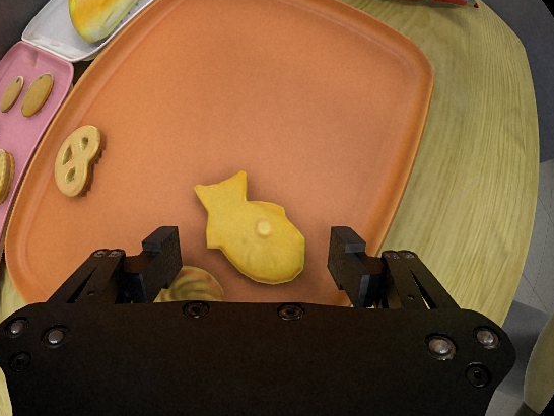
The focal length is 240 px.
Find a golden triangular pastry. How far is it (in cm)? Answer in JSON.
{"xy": [106, 3], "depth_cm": 11.7}
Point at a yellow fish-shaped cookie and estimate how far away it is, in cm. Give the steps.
Location: (278, 240)
Endpoints: (199, 184), (296, 276)
Apparent span = √((296 − 199)² + (276 − 184)²) = 134 px
Physical span ≈ 6.3 cm
Distance from the camera = focal length × physical span / apparent span = 240 × 6.3 / 134 = 11.3 cm
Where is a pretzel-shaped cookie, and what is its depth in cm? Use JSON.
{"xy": [84, 150], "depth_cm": 11.7}
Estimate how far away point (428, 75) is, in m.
0.121
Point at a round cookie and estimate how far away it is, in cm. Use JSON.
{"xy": [45, 86], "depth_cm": 12.5}
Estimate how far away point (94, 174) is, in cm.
12.4
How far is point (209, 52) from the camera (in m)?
0.133
